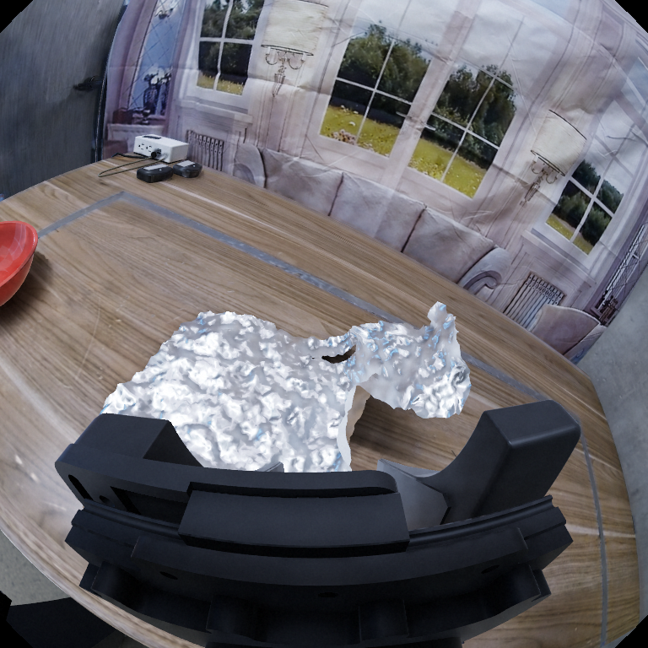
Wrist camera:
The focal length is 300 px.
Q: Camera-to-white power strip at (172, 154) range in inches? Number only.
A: 22.8
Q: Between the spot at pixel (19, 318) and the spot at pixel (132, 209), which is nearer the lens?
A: spot at pixel (19, 318)
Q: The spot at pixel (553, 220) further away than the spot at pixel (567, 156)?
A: yes
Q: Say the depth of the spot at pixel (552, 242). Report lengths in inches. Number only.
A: 21.4
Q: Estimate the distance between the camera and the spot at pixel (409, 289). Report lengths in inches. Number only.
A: 21.2
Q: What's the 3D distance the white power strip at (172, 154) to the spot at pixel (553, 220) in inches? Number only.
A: 35.8
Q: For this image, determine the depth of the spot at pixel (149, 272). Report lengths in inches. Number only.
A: 13.2
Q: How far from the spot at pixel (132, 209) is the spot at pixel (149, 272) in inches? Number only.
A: 7.2
